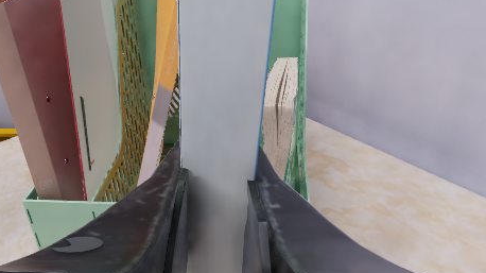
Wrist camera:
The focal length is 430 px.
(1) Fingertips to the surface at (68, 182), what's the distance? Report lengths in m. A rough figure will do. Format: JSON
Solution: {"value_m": 0.43}
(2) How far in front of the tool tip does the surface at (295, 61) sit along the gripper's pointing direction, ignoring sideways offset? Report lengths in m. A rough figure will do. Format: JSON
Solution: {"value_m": 0.27}
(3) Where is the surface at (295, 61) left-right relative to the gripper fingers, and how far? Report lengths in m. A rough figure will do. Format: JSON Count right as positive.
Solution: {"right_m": 0.08}
